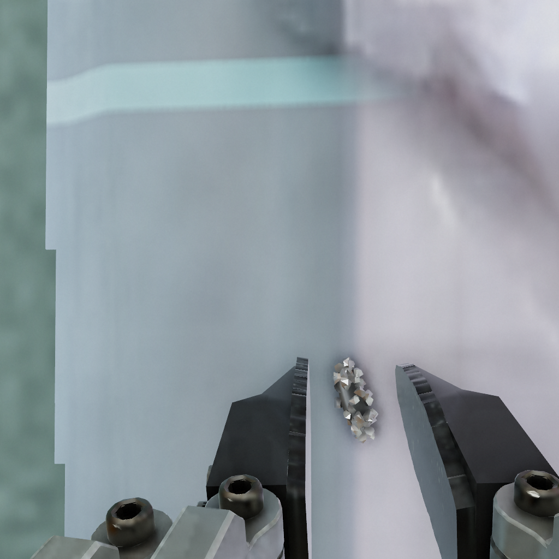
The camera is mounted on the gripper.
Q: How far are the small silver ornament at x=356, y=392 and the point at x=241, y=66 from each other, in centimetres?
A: ~10.5 centimeters
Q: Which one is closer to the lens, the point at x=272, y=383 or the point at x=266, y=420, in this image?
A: the point at x=266, y=420
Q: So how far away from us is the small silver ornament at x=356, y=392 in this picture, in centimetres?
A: ~16.2 centimeters
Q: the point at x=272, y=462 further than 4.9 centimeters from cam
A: yep
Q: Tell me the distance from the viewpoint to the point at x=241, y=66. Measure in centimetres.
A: ~17.2 centimeters
